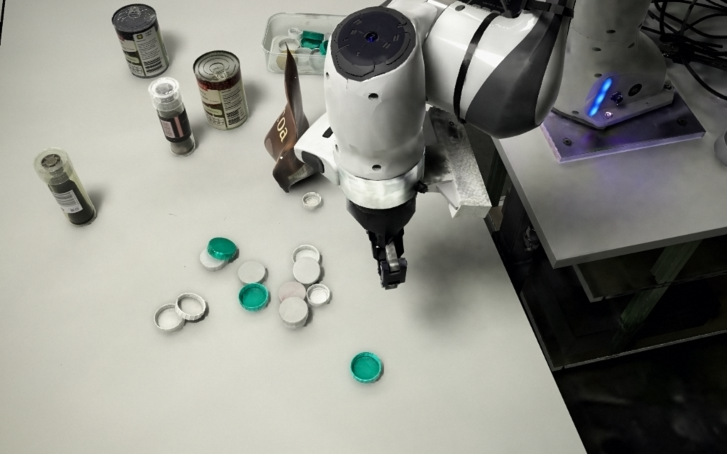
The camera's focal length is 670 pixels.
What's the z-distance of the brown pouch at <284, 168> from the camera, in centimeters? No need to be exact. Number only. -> 100
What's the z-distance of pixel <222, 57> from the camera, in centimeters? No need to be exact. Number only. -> 109
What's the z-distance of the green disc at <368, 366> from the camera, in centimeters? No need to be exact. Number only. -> 89
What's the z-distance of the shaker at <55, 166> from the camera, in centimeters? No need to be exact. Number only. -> 92
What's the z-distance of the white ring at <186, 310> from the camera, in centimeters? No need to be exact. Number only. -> 92
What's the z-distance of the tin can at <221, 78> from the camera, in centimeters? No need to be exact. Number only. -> 106
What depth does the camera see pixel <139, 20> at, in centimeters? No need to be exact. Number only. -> 115
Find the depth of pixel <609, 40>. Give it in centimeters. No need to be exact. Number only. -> 99
